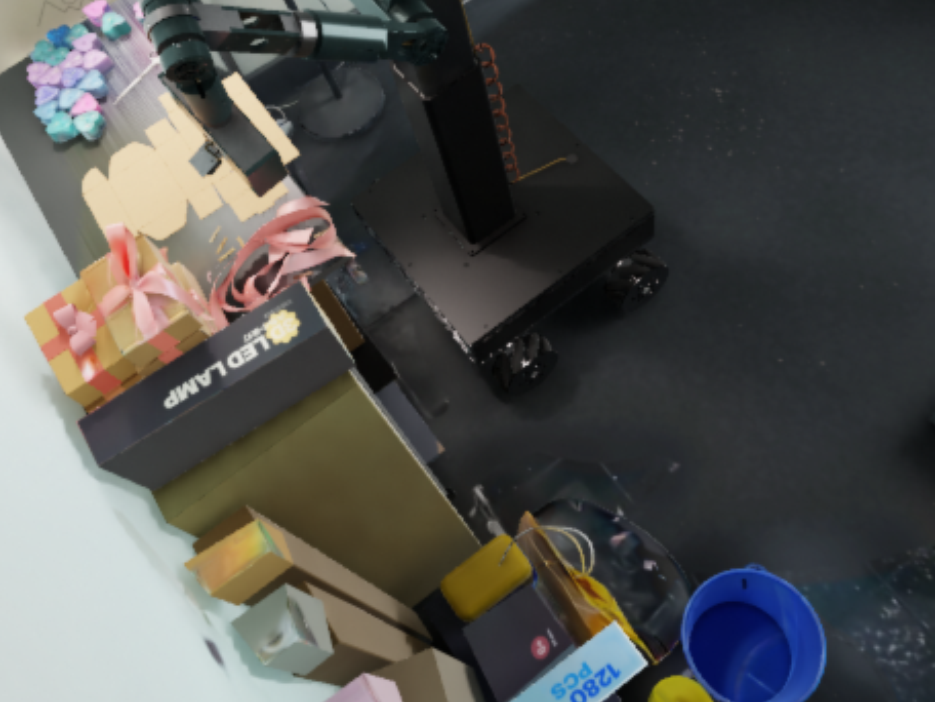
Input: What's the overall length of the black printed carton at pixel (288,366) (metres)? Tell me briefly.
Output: Somewhere around 0.30 m.
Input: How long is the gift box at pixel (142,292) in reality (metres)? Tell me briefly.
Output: Estimated 0.14 m.
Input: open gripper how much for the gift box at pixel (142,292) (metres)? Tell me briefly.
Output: The gift box at pixel (142,292): about 0.09 m.
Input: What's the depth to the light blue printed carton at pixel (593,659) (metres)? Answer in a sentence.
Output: I'd say 1.35 m.
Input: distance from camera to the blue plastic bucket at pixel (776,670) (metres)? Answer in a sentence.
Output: I'd say 1.77 m.
